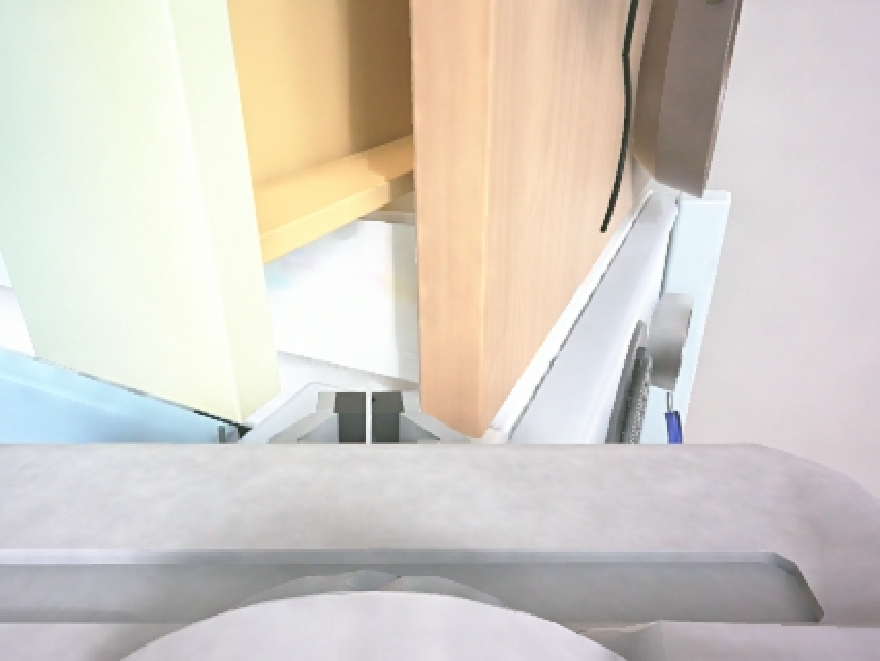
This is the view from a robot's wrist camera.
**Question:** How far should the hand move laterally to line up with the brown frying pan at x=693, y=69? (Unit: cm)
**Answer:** right 23

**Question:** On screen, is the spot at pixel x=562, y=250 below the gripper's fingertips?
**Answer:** no

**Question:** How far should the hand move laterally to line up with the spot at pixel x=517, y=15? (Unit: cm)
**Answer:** right 5

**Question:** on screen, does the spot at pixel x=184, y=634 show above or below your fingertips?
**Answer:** below

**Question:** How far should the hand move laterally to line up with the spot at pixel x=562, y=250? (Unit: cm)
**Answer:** right 11

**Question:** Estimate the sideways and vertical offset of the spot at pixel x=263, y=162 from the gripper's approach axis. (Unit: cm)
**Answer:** left 5; up 7

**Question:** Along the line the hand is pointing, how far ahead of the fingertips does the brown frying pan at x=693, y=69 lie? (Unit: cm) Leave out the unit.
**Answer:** 29

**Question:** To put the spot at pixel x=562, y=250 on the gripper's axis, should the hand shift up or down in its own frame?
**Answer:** up

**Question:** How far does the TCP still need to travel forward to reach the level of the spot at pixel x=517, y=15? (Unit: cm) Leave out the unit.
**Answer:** 5

